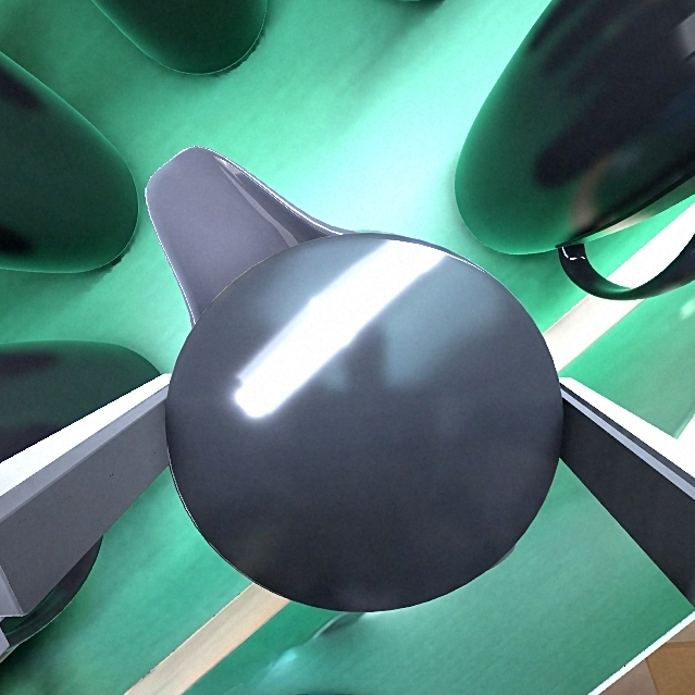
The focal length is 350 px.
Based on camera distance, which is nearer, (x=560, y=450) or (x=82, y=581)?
(x=560, y=450)

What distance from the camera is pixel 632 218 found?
0.555 feet

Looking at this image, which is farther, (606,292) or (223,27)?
(223,27)

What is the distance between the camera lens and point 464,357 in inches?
2.43

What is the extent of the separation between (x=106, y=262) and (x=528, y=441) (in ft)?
1.076

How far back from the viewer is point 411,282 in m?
0.062

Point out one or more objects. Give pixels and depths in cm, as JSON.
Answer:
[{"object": "lid", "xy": [293, 446], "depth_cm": 6.3}]

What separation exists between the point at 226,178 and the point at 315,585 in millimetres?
87

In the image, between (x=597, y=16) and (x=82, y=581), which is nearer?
(x=597, y=16)

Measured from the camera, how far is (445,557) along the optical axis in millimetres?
66

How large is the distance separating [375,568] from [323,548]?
0.012 meters

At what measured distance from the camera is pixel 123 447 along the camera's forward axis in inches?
2.27

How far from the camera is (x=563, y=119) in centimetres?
14.9

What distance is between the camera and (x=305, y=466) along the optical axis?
6.4 cm

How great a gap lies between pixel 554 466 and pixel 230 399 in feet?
0.212

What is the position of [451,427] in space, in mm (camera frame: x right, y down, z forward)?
(21, 16, 62)

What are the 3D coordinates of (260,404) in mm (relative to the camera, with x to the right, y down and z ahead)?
(-14, 11, 64)

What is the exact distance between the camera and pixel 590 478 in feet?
0.181
